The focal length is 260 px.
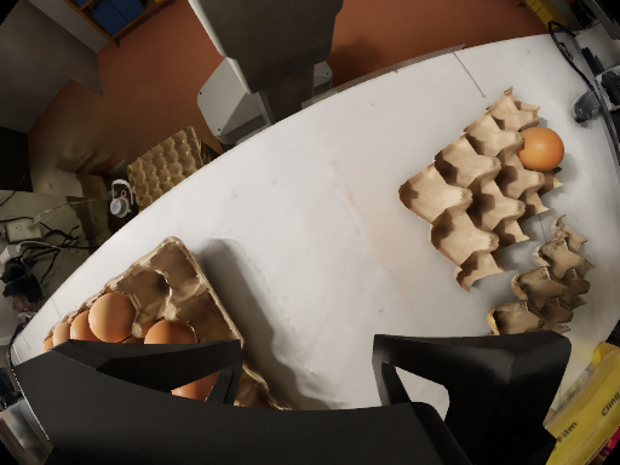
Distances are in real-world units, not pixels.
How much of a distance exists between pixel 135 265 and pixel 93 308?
56mm

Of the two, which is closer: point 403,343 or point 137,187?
point 403,343

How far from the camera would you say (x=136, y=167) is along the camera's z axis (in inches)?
28.61

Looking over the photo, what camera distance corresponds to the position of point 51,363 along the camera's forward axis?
2.4cm

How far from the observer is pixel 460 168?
0.20 m

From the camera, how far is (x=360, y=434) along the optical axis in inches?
0.88

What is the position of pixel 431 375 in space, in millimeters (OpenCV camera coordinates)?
(29, 34, 50)

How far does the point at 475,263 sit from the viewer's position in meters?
0.21

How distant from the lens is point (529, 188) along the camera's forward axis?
18.6 cm

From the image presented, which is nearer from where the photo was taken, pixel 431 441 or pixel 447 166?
pixel 431 441

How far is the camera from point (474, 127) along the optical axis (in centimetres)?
20.6

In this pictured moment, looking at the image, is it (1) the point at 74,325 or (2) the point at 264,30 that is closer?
(1) the point at 74,325

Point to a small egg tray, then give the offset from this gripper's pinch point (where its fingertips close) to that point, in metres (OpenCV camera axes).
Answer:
(546, 308), offset (0.286, 0.039, 0.104)

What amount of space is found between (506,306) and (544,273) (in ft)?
0.19

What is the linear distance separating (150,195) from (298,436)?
87.3 cm

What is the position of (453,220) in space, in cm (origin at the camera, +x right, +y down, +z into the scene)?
(12.8, -1.0, 20.5)

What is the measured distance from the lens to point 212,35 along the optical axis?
8.59 inches

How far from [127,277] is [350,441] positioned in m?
0.23
